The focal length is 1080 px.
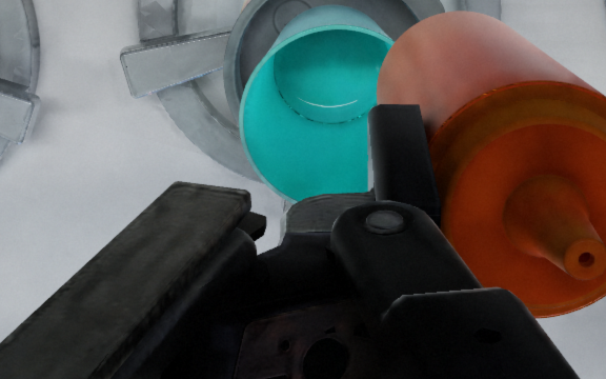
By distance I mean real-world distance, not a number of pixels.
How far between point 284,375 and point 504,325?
0.032 meters

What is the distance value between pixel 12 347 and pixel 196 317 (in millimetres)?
21

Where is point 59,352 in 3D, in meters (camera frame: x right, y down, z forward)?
(-0.021, 0.014, 0.091)

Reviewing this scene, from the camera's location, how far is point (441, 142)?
15.2 centimetres

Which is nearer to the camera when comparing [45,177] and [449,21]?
[449,21]

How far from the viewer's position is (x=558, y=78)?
152 millimetres

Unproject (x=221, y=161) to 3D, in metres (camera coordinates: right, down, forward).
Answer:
(-0.030, -0.010, 0.404)

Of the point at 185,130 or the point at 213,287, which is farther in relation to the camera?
the point at 185,130

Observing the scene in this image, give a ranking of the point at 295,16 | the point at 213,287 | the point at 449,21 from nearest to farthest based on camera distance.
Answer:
the point at 213,287
the point at 449,21
the point at 295,16

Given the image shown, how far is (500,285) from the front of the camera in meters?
0.150

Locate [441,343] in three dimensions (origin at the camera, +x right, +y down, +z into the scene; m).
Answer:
(0.012, 0.013, 0.093)

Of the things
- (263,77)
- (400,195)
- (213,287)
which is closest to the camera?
(213,287)

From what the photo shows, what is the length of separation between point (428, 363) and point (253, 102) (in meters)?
0.200

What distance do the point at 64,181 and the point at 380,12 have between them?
15.4 cm

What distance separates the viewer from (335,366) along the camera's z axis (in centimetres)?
12.1

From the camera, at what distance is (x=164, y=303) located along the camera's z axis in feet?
0.329

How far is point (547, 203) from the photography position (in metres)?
0.140

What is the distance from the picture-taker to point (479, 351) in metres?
0.092

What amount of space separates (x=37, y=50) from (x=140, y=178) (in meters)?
0.063

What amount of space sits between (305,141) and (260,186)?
4.07 inches

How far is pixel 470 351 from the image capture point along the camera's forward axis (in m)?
0.092

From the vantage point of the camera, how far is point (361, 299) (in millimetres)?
112
